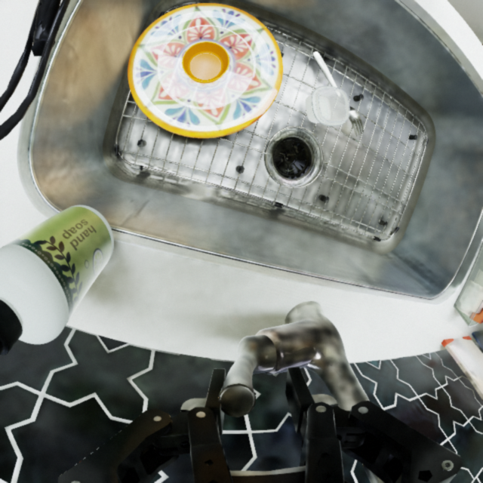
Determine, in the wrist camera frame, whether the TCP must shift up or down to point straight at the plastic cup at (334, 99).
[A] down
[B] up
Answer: B
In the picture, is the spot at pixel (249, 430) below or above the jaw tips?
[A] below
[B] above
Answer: A
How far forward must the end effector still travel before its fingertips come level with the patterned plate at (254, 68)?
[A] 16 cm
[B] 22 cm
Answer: B
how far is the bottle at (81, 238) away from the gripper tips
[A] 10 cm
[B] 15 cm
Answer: B
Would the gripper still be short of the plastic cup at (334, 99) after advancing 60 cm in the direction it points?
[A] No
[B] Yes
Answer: A
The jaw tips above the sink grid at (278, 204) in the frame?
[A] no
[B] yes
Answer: A
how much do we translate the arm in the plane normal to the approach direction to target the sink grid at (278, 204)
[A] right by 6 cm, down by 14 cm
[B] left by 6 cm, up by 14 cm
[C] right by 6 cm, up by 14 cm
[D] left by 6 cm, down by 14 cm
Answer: C
